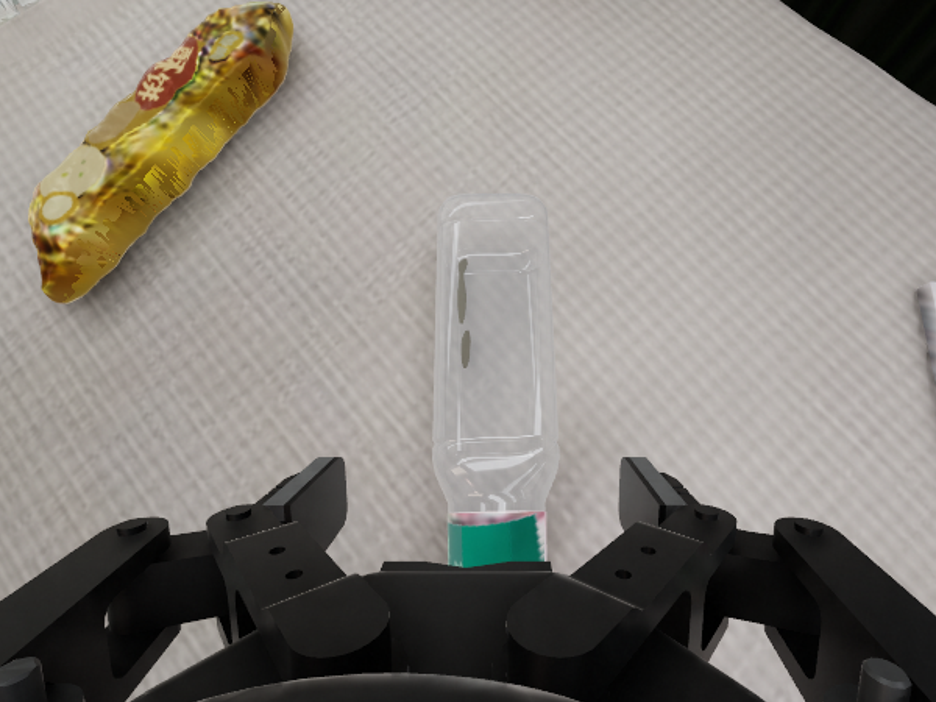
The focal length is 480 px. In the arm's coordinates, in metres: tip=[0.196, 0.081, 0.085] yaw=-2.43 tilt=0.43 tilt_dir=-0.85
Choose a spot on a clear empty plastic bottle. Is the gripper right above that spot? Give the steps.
Clear empty plastic bottle: pixel (493, 339)
Going straight down, the gripper lands at: (488, 484)
Gap right in the picture ≈ 0.001 m
Gap up in the picture ≈ 0.061 m
Picture right, in the arm's axes = (cos(yaw), sin(yaw)) = (cos(-2.43), sin(-2.43)) = (-0.757, -0.653)
Picture up, in the arm's axes = (-sin(yaw), cos(yaw)) = (0.653, -0.757)
Move = gap right * picture right + gap up * picture up = 0.001 * (-0.757, -0.653) + 0.061 * (0.653, -0.757) = (0.039, -0.047) m
New position = tip + move = (0.196, 0.081) + (0.039, -0.047) = (0.235, 0.034) m
Distance to move = sqrt(0.039^2 + (-0.047)^2) = 0.061 m
Lined up (within 0.02 m)? 0.061 >= 0.02, so no
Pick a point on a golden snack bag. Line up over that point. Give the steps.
Golden snack bag: pixel (241, 53)
Going straight down, the gripper lands at: (488, 484)
Gap right in the picture ≈ -0.151 m
Gap up in the picture ≈ 0.249 m
Picture right, in the arm's axes = (cos(yaw), sin(yaw)) = (cos(-2.43), sin(-2.43)) = (-0.757, -0.653)
Picture up, in the arm's axes = (-sin(yaw), cos(yaw)) = (0.653, -0.757)
Move = gap right * picture right + gap up * picture up = -0.151 * (-0.757, -0.653) + 0.249 * (0.653, -0.757) = (0.277, -0.090) m
New position = tip + move = (0.196, 0.081) + (0.277, -0.090) = (0.473, -0.009) m
Distance to move = sqrt(0.277^2 + (-0.090)^2) = 0.291 m
Lined up before the move (within 0.02 m)? 0.291 >= 0.02, so no
